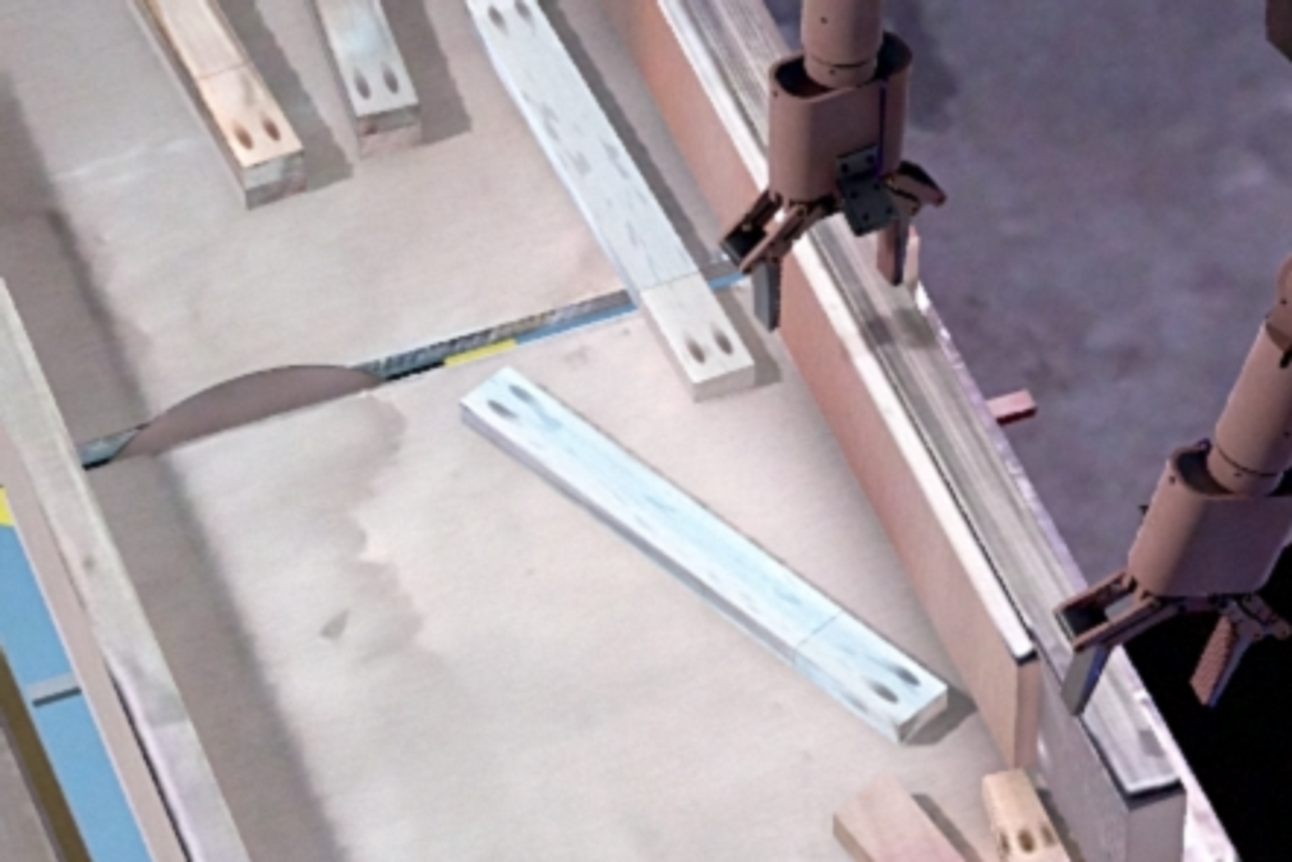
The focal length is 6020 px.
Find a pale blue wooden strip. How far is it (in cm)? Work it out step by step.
Pixel: (723, 571)
Endpoints: (623, 543), (668, 482)
Size in the image = √((668 - 623)² + (543 - 482)²) = 76 px
Physical size ≈ 4.8 cm
Depth = focal length × physical size / size in the image = 6020 × 4.8 / 76 = 380.2 cm
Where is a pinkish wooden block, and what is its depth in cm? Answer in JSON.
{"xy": [887, 857], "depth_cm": 360.4}
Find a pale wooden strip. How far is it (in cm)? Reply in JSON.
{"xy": [641, 261], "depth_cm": 390.9}
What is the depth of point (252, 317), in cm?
390.3
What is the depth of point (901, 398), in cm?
372.2
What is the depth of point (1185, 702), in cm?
446.1
